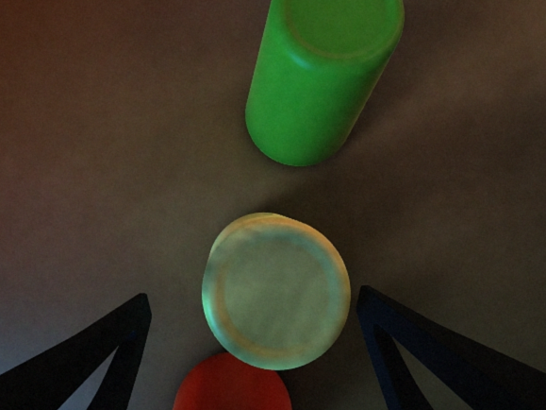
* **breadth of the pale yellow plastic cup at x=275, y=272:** 53 mm
